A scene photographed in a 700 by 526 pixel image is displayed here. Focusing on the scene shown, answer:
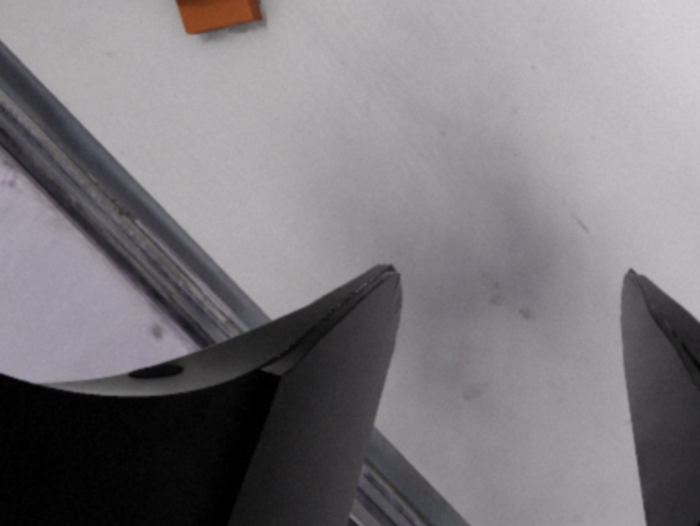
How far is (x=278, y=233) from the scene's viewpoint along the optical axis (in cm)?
32.2

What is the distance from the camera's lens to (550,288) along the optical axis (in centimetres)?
28.4

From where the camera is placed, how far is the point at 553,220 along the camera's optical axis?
27.2 cm

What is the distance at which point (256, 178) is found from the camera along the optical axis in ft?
1.033

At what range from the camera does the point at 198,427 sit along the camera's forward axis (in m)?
0.076

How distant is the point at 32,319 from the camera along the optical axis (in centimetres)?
38.3

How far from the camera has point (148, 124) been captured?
323 millimetres

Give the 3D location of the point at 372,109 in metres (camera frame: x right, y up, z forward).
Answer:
(0.013, 0.072, 0.283)

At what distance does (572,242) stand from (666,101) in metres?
0.078

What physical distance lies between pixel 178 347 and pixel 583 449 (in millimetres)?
221

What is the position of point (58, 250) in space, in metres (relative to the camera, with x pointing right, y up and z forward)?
(-0.141, 0.010, 0.362)

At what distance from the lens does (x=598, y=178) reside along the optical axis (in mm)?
258

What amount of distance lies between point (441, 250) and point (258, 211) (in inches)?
3.67

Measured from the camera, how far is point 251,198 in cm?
32.0

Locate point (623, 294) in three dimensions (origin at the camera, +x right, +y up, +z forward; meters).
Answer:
(0.065, -0.008, 0.135)
